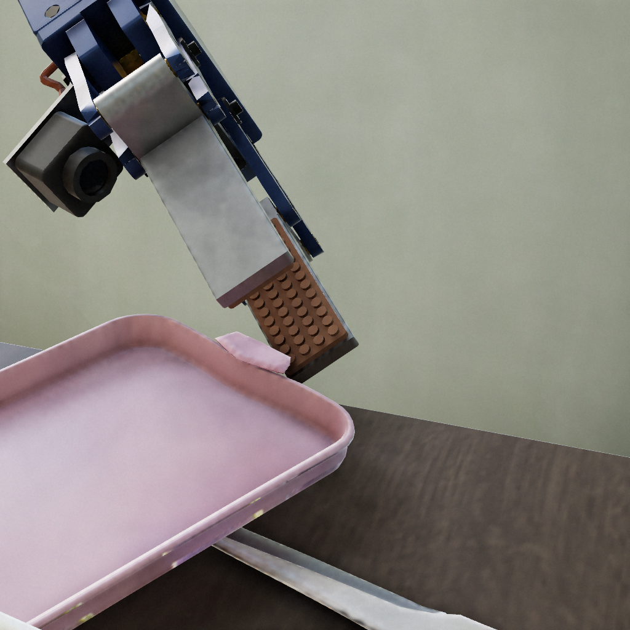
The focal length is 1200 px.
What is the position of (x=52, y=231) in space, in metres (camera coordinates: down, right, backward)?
(-0.110, -0.344, -1.576)

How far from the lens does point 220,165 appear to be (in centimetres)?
32.2

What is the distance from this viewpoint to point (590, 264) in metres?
1.38

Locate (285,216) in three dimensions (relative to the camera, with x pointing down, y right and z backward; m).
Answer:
(-0.030, -0.009, -0.373)

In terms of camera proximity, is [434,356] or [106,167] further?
[434,356]

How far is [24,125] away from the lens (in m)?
1.52

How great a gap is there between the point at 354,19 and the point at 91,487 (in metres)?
1.11

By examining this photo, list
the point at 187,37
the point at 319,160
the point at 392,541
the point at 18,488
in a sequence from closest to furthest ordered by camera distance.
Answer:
1. the point at 18,488
2. the point at 392,541
3. the point at 187,37
4. the point at 319,160

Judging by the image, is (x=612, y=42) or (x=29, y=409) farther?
(x=612, y=42)

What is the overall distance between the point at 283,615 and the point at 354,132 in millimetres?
1142

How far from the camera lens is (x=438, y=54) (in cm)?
132.8

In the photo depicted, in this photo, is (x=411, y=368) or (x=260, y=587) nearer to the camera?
(x=260, y=587)

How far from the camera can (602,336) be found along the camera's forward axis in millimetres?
1413

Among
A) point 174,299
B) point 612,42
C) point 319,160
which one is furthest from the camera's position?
point 174,299

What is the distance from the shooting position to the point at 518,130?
133.8 centimetres

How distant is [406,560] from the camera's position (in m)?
0.31

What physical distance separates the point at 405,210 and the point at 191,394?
1.10m

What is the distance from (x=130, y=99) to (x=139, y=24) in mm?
42

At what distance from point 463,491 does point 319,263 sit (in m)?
1.15

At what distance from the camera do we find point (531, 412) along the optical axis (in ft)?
4.86

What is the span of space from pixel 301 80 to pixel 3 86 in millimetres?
392

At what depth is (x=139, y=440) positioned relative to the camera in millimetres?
315

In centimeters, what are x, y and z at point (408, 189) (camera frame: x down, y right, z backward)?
(-14.7, 11.0, -140.5)
